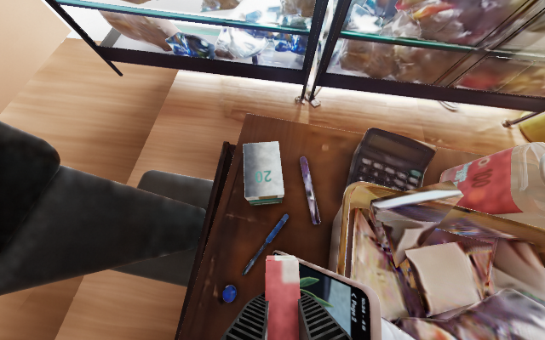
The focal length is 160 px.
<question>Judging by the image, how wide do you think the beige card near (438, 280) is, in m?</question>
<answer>Roughly 0.062 m.</answer>
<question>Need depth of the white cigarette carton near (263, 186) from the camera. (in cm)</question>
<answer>Roughly 23.6 cm.</answer>
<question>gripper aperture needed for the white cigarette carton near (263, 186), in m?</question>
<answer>Roughly 0.056 m.</answer>
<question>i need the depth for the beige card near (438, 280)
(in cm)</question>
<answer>Roughly 17.9 cm.</answer>
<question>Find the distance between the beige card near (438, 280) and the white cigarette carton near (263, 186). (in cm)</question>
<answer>Roughly 22.3 cm.</answer>
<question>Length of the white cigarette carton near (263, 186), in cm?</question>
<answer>Roughly 8.7 cm.</answer>
